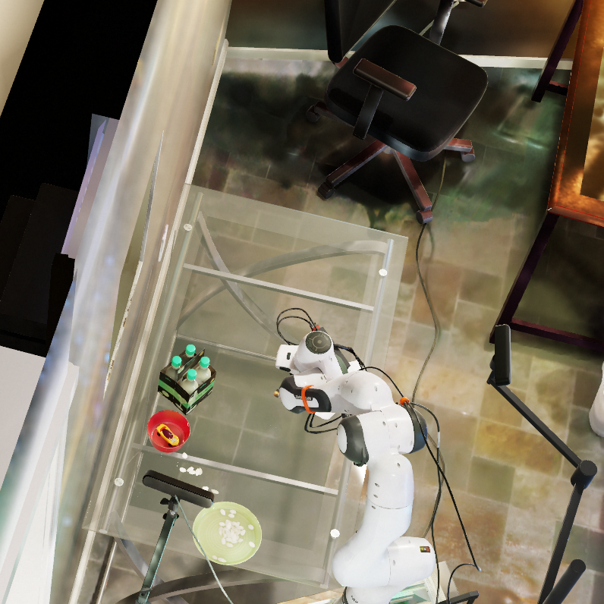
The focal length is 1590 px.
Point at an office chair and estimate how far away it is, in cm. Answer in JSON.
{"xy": [443, 86], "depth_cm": 570.8}
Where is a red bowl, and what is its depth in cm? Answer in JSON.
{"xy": [178, 429], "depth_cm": 438.5}
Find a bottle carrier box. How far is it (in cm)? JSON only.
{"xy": [184, 404], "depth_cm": 438.2}
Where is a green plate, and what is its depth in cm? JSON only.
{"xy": [210, 516], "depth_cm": 424.6}
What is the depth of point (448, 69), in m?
5.760
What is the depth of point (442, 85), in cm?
571.1
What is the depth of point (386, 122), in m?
5.576
